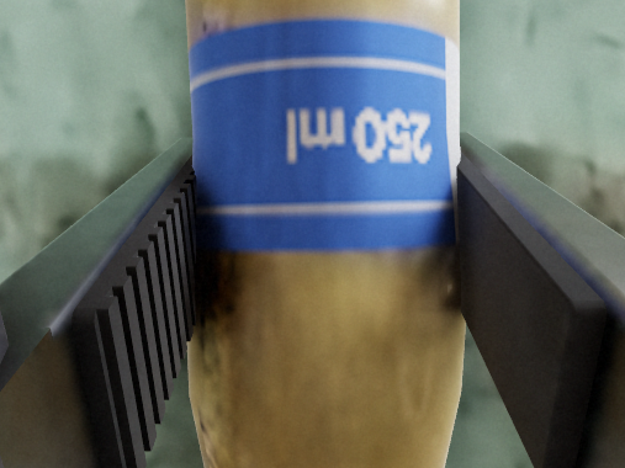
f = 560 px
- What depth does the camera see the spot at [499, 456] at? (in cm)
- Approximately 12.5 centimeters.
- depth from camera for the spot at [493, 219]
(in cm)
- Approximately 6.9 centimeters.
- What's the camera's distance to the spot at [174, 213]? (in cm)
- Approximately 7.2 centimeters.
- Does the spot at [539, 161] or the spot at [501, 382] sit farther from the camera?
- The spot at [539, 161].
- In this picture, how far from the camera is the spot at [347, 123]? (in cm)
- Approximately 7.5 centimeters.
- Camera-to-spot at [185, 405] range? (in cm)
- Approximately 12.5 centimeters.
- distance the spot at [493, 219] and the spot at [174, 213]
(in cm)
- Approximately 4.0 centimeters.
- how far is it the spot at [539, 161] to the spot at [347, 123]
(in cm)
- Approximately 6.4 centimeters.
